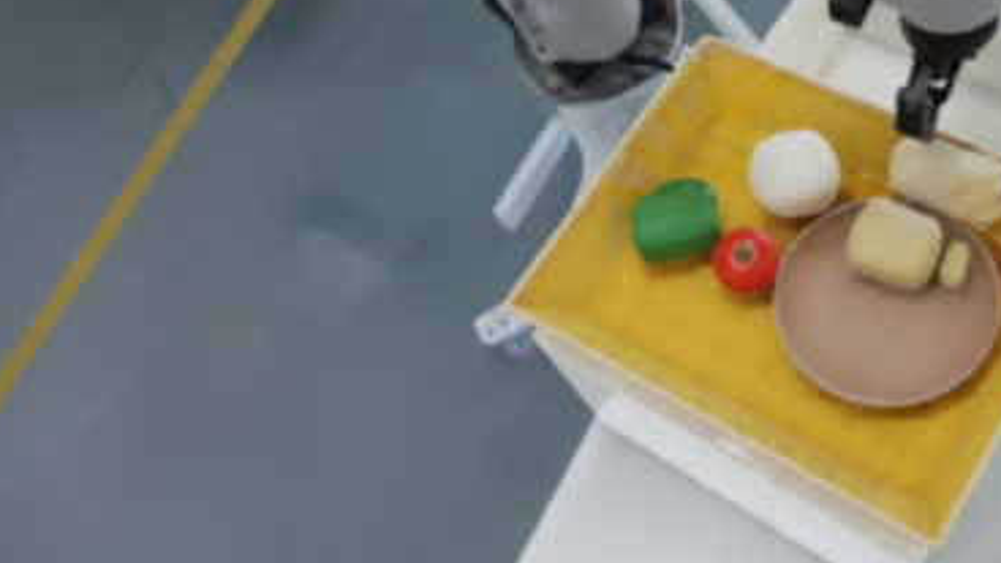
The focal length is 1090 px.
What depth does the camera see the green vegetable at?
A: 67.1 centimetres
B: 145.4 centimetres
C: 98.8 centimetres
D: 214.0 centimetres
C

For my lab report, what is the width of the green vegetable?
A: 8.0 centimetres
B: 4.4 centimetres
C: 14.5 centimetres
A

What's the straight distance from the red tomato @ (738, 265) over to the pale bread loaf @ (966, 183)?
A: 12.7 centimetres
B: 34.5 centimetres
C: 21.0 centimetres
C

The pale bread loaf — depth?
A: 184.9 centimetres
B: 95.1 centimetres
B

